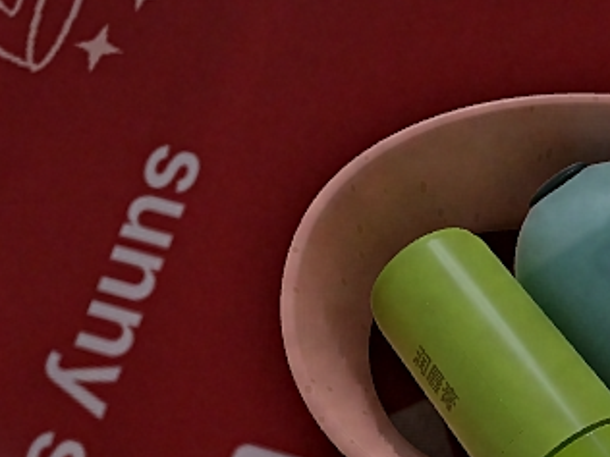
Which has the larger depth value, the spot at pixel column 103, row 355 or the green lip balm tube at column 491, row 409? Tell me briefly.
The spot at pixel column 103, row 355, by depth.

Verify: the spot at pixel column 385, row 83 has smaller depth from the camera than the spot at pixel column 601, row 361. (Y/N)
N

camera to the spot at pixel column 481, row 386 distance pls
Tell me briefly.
About 13.7 centimetres from the camera.

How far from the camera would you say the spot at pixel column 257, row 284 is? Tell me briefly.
Depth: 16.3 centimetres.

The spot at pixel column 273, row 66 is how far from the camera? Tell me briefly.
17.3 centimetres, roughly.

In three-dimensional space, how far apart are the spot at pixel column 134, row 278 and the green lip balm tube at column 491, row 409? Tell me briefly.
Roughly 5.2 centimetres in a straight line.

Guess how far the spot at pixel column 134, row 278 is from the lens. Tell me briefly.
Approximately 16.4 centimetres.

